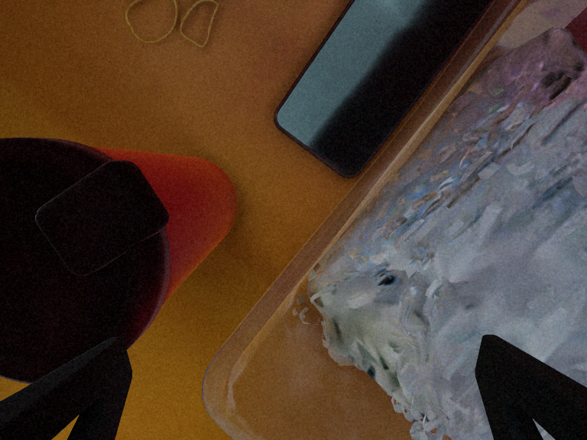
Looking through the camera, the rubber band at <176, 16> is about 29 cm away.
Measured from the camera, pixel <76, 245> is 12 cm away.
Looking at pixel <82, 227> and pixel <579, 135>, the one further back is pixel <579, 135>.
From the look of it, pixel <91, 382> is 9 cm from the camera.
The depth of pixel <518, 90> is 23 cm.
The distance from the camera to pixel <349, 305> is 27 cm.
